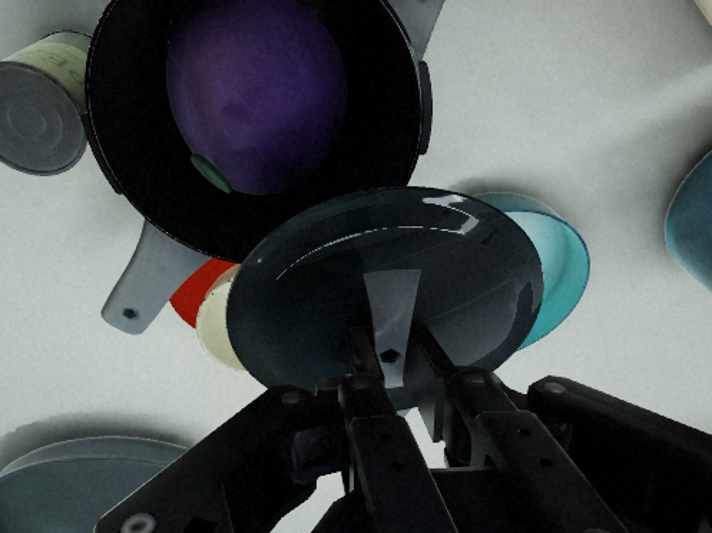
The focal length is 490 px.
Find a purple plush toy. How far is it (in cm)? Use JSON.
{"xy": [274, 109], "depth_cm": 17.1}
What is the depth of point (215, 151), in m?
0.182
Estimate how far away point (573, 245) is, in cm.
28.5
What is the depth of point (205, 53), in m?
0.164
